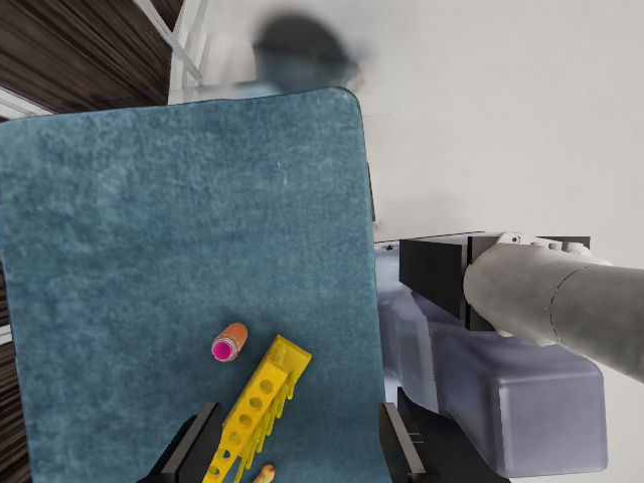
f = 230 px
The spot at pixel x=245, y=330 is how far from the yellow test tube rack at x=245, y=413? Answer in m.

about 0.123 metres

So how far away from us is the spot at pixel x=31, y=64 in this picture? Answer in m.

about 0.471 metres

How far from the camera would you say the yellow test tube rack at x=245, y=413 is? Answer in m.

about 0.340 metres

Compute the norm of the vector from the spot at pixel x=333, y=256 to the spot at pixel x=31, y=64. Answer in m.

about 0.770 metres

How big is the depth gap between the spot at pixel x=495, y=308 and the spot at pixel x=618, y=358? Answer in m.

about 0.144 metres

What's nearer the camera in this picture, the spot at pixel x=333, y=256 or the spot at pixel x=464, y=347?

the spot at pixel x=333, y=256

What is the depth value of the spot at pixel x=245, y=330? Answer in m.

about 0.412 metres

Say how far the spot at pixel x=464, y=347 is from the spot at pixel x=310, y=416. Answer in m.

about 0.349 metres

